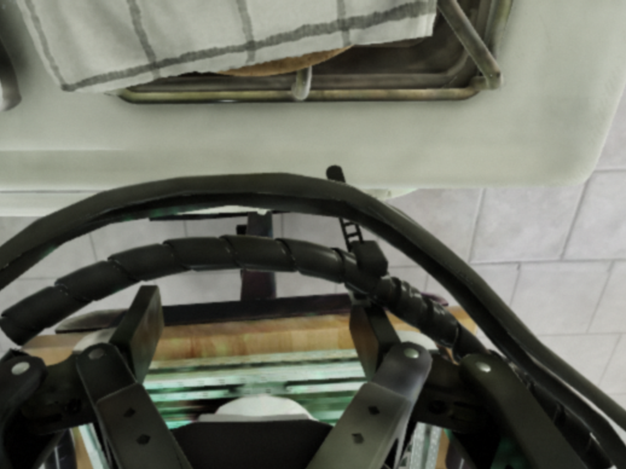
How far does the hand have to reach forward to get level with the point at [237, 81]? approx. 102 mm
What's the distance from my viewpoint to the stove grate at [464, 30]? approx. 185 mm
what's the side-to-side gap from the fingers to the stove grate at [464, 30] right 96 mm
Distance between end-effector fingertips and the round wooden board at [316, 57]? approx. 107 mm
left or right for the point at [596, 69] right
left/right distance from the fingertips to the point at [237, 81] left 13 mm
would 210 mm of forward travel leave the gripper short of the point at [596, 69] no
